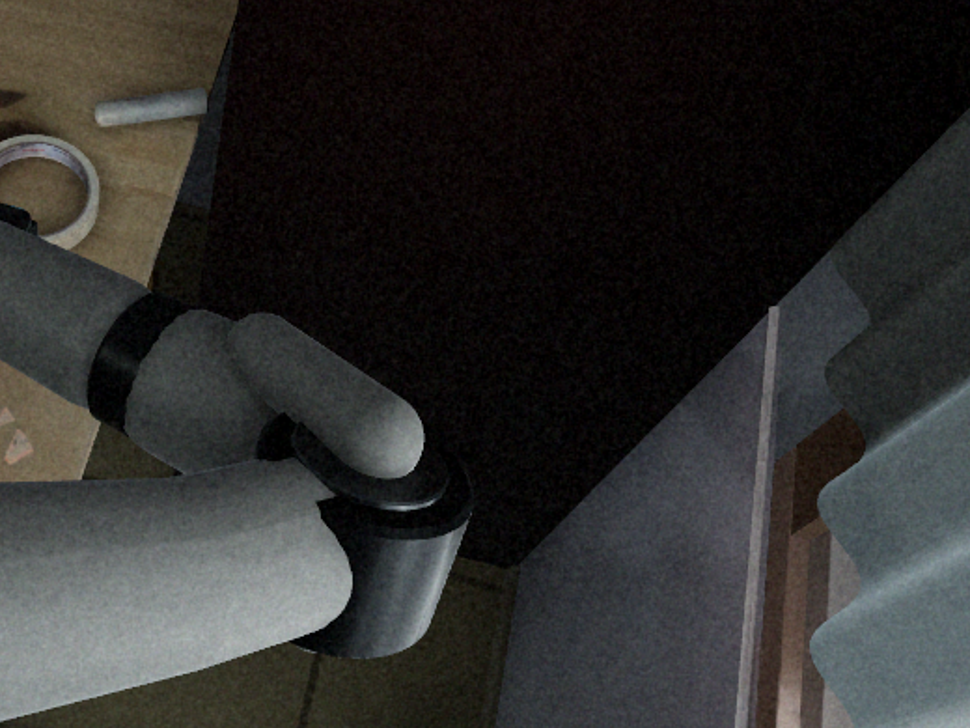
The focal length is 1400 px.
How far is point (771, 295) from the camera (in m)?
1.140
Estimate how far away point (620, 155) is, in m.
1.020
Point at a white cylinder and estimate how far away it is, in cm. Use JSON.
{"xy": [131, 109], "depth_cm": 113.7}
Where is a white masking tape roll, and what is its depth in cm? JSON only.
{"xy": [81, 163], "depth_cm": 110.3}
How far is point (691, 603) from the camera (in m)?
1.161
